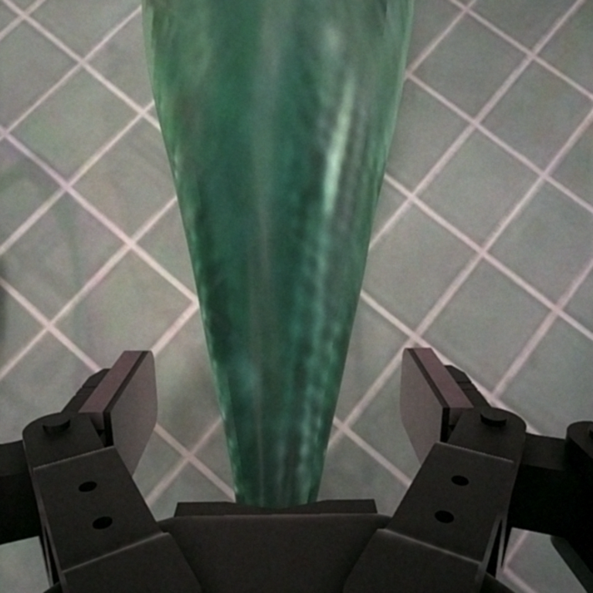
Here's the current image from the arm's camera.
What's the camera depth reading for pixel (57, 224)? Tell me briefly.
The estimated depth of pixel (57, 224) from the camera is 23.3 centimetres.

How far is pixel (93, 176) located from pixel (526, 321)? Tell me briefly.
Straight-line distance, pixel (93, 176) to pixel (526, 321): 19.5 centimetres.

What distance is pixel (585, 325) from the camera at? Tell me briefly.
From where the picture was taken, pixel (585, 325) is about 22.8 centimetres away.

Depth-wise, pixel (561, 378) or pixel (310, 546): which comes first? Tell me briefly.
Of pixel (561, 378) and pixel (310, 546), the one in front from the camera's view is pixel (310, 546).

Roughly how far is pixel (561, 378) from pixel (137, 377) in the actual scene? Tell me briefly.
The straight-line distance between pixel (561, 378) and pixel (137, 377) is 17.3 centimetres.

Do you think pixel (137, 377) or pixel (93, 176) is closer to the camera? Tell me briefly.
Checking pixel (137, 377) against pixel (93, 176), the one with less depth is pixel (137, 377).

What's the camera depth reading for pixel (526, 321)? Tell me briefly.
Along the camera's viewing axis, pixel (526, 321) is 22.8 centimetres out.

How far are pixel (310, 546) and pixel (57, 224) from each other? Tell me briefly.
The distance from pixel (310, 546) to pixel (57, 224) is 20.0 centimetres.

